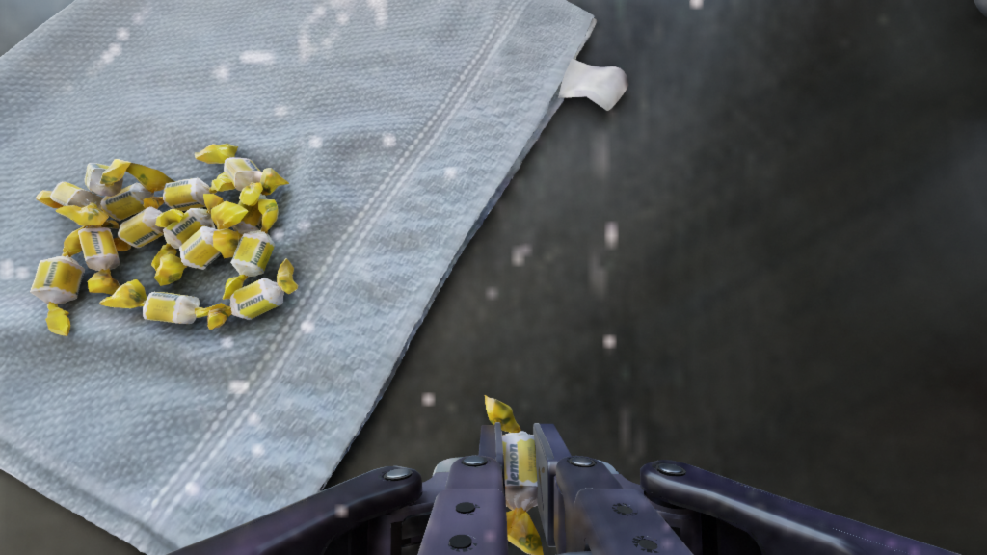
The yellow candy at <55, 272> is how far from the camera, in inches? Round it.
8 in
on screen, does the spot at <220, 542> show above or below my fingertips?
below
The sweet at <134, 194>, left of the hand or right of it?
left
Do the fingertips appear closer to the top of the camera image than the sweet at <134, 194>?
no
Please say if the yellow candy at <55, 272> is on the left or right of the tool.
left
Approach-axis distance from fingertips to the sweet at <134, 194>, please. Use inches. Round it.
3 in
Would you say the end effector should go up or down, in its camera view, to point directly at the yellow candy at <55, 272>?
up
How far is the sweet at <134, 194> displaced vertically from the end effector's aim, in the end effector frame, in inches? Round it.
up 5 in
